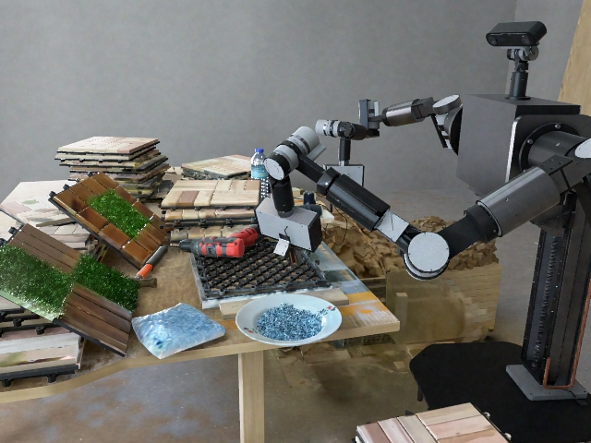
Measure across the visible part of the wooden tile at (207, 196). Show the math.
Physical span ~ 29.0 cm
Opposite edges: (166, 196), (260, 196)
Span in the image = 260 - 166 = 94 px
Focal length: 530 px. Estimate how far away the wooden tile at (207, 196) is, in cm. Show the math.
Depth = focal length * physical span / span in the image = 530 * 29.0 / 94 = 163.5 cm
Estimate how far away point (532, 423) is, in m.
1.54
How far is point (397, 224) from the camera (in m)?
1.00
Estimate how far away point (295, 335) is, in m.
1.06
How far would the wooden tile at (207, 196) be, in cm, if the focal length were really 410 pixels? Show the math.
Depth = focal length * physical span / span in the image = 410 * 29.0 / 94 = 126.5 cm
